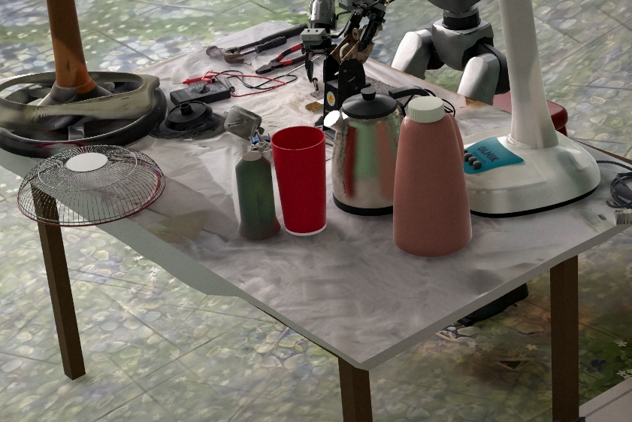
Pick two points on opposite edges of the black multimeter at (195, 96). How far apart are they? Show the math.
Real span: about 13.8 cm
Opposite edges: (172, 102), (228, 88)
Span in pixels = sqrt((228 - 172)^2 + (102 - 88)^2) = 58 px
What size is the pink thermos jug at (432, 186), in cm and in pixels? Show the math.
Real span: about 27.3 cm
Opposite edges: (432, 121), (432, 257)
Span in pixels = 257 - 121 = 136 px
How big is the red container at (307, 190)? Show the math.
Real span: about 22.1 cm
Opposite edges: (297, 125), (300, 235)
Span in pixels = sqrt((300 - 297)^2 + (235 - 125)^2) = 110 px
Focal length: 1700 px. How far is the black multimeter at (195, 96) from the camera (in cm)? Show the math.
Depth = focal length * real span / span in pixels = 1700 * 13.8 / 58 = 404.5 cm
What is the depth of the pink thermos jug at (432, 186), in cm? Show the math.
Depth = focal length * real span / span in pixels = 1700 * 27.3 / 136 = 341.2 cm
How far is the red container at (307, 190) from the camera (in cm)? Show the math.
Depth = focal length * real span / span in pixels = 1700 * 22.1 / 110 = 341.5 cm
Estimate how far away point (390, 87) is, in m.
4.03
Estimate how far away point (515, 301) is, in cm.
439.1
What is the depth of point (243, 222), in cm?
345.1
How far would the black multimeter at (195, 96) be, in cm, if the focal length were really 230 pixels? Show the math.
Depth = focal length * real span / span in pixels = 230 * 13.8 / 58 = 54.7 cm
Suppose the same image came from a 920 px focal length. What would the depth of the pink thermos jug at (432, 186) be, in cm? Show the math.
Depth = focal length * real span / span in pixels = 920 * 27.3 / 136 = 184.7 cm
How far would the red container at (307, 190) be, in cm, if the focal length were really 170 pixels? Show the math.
Depth = focal length * real span / span in pixels = 170 * 22.1 / 110 = 34.2 cm
